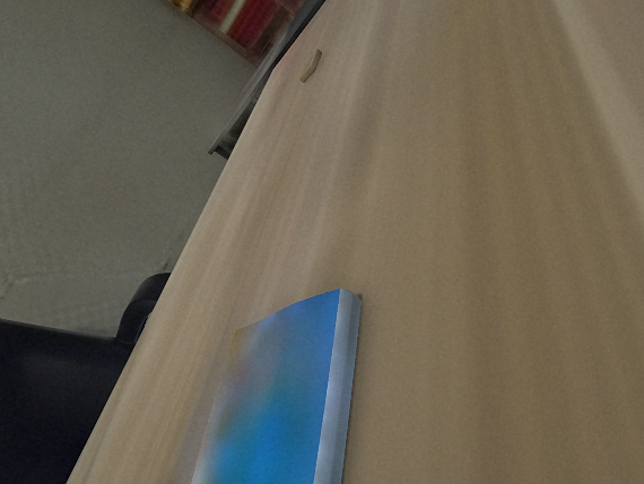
**Question:** what is distance of the blue rectangular slab at (253, 423) to the camera
a. 353 millimetres
b. 169 millimetres
c. 511 millimetres
d. 244 millimetres
**Answer:** b

**Question:** Point (208, 482) is how far from the camera?
a. 169 millimetres
b. 260 millimetres
c. 109 millimetres
d. 71 millimetres
**Answer:** a

**Question:** Am I right that point (319, 392) is closer to the camera than point (3, 372), or not?
a. No
b. Yes
**Answer:** b

**Question:** Distance from point (259, 437) to point (321, 299)?
a. 21 millimetres
b. 13 millimetres
c. 54 millimetres
d. 33 millimetres
**Answer:** c

**Question:** Distance from camera: which is greater, point (259, 437) or point (10, 429)?
a. point (259, 437)
b. point (10, 429)
**Answer:** b

**Question:** In this image, is point (313, 336) over 400 millimetres away from the camera?
a. No
b. Yes
**Answer:** a

**Question:** distance camera point (321, 299)
a. 422 millimetres
b. 271 millimetres
c. 174 millimetres
d. 112 millimetres
**Answer:** c

